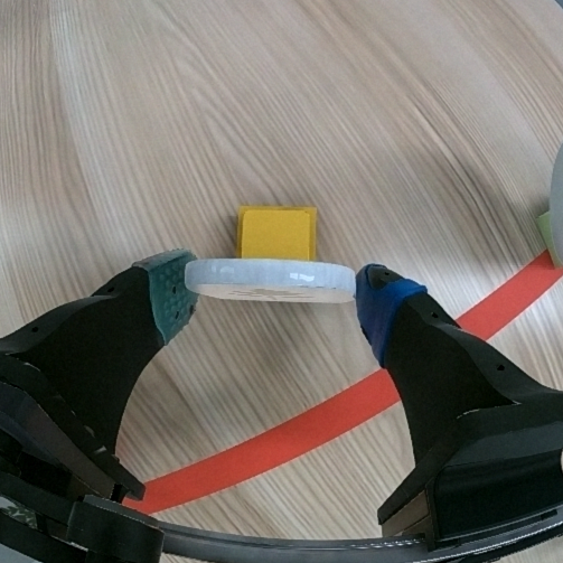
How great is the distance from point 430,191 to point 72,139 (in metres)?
0.206

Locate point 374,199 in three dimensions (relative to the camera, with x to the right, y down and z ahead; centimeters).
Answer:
(4.5, -3.9, 15.6)

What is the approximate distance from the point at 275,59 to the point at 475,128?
0.390ft

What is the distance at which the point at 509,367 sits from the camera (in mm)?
55

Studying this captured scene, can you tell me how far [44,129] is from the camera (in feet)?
0.550

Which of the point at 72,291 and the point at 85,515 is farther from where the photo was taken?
the point at 72,291

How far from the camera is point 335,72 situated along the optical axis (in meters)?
0.159

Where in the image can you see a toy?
[264,230]

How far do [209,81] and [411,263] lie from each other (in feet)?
0.476

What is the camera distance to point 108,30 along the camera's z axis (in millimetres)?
168

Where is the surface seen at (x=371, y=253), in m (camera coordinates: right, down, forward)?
(0.042, -0.013, 0.155)

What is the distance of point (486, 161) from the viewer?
15.3 cm

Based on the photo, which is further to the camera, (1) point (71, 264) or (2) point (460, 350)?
(1) point (71, 264)

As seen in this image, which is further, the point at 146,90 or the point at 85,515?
the point at 146,90

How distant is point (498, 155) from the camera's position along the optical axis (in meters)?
0.153

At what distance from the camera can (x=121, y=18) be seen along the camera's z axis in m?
0.168

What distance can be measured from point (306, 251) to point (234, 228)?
4.5cm

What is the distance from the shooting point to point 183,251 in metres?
0.107
